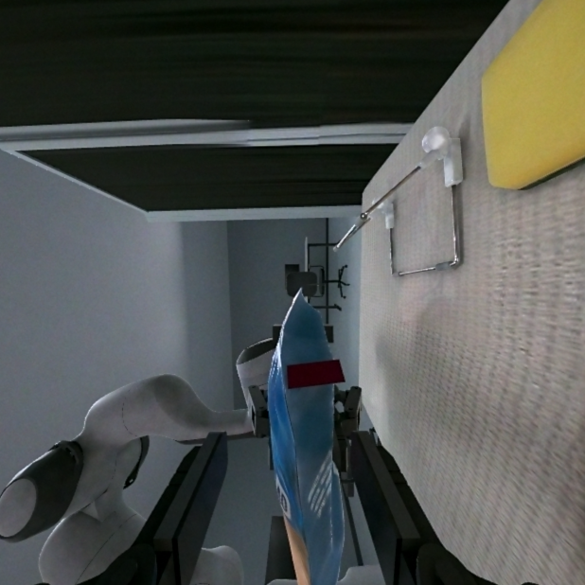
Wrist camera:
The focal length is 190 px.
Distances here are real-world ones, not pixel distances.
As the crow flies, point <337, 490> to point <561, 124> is 24.7cm.
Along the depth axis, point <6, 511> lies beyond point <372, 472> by 20.4cm.
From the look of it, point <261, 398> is 19.7cm from the camera.
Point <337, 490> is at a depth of 11.4cm.
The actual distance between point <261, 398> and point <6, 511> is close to 44.4cm.
